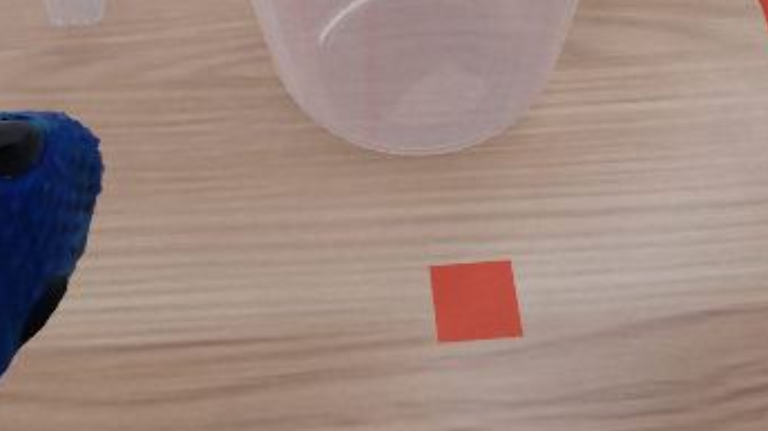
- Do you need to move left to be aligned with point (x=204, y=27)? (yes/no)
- Yes
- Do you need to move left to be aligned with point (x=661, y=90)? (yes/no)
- No
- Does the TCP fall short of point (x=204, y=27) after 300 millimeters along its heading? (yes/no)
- No
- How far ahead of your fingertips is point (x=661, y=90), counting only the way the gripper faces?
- 12.1 centimeters
